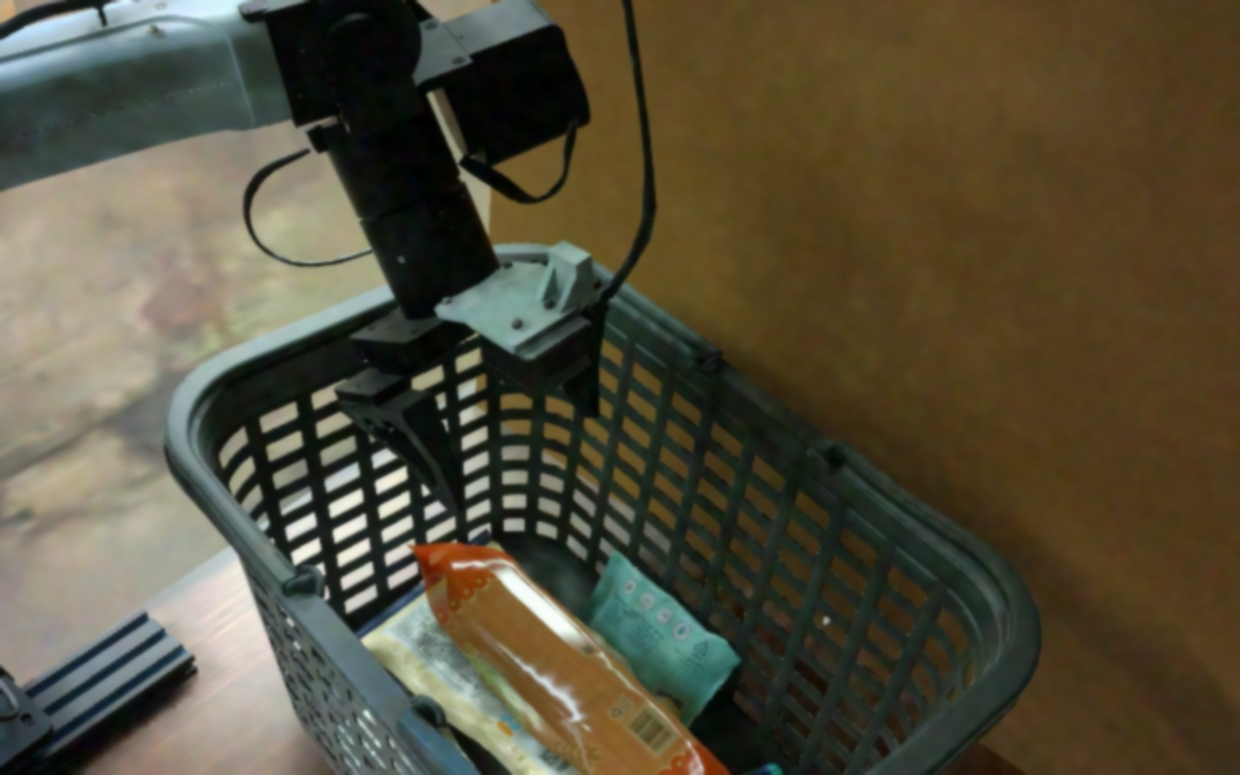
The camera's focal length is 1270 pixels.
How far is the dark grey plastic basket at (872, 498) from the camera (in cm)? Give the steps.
Actual span ~ 38.6 cm
Edges: (216, 528), (965, 528)
Apparent span = 965 - 216 = 749 px
Depth = focal length * actual span / apparent span = 1270 * 38.6 / 749 = 65.4 cm
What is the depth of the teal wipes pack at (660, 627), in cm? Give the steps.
Actual span ~ 5.2 cm
Edges: (629, 664), (679, 605)
Apparent span = sqrt((679 - 629)**2 + (664 - 605)**2) = 77 px
Depth = focal length * actual span / apparent span = 1270 * 5.2 / 77 = 85.8 cm
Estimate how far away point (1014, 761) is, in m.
0.887
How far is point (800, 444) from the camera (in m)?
0.727
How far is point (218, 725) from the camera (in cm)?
86.5
